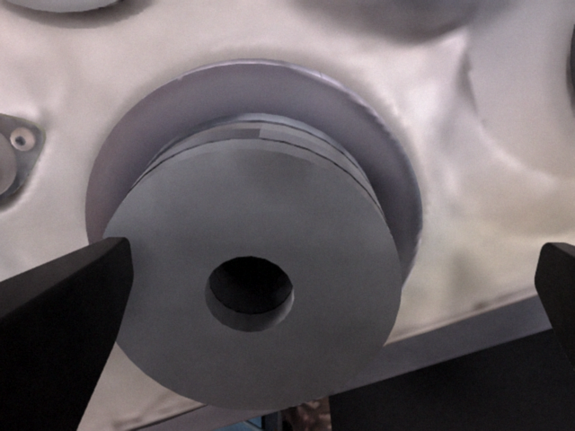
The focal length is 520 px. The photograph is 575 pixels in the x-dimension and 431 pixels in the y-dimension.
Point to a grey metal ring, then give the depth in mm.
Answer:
(357, 178), 125 mm

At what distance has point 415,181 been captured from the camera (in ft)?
0.484

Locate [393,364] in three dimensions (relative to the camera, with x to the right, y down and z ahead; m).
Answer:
(0.047, 0.066, 0.231)

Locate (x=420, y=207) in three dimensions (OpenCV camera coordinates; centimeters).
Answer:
(3.8, -0.2, 15.1)

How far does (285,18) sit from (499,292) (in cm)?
11.3

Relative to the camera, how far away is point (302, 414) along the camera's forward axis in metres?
1.272

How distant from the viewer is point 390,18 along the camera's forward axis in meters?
0.140

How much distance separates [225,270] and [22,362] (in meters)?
0.080

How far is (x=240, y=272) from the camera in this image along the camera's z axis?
155mm

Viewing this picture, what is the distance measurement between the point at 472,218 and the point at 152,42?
4.29 inches

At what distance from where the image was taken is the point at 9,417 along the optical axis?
0.070 metres

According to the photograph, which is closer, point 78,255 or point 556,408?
point 78,255

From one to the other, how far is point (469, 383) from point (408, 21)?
219mm

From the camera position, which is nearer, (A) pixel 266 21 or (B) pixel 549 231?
(A) pixel 266 21

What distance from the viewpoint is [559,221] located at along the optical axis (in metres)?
0.165

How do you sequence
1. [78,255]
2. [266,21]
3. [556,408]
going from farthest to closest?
1. [556,408]
2. [266,21]
3. [78,255]

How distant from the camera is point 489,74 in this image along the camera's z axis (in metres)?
0.146

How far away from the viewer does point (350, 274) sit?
12.4cm
